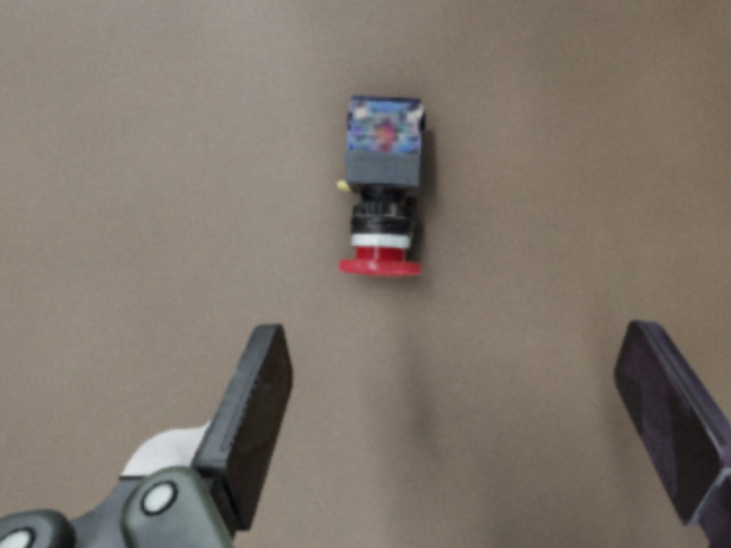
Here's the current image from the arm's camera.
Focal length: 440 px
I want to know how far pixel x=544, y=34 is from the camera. Pixel x=544, y=34 sits about 20.3 cm away.
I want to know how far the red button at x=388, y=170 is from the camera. The red button at x=388, y=170 sits about 18.4 cm away.
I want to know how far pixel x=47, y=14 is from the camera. Pixel x=47, y=14 sits about 22.5 cm away.
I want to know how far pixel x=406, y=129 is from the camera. Pixel x=406, y=129 sits about 18.4 cm away.
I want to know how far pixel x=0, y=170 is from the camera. Pixel x=0, y=170 sits about 23.3 cm away.
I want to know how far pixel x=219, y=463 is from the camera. Pixel x=219, y=463 sits about 8.1 cm away.
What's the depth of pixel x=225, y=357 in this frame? Somewhere near 23.0 cm.
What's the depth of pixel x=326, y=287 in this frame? The depth is 22.3 cm.
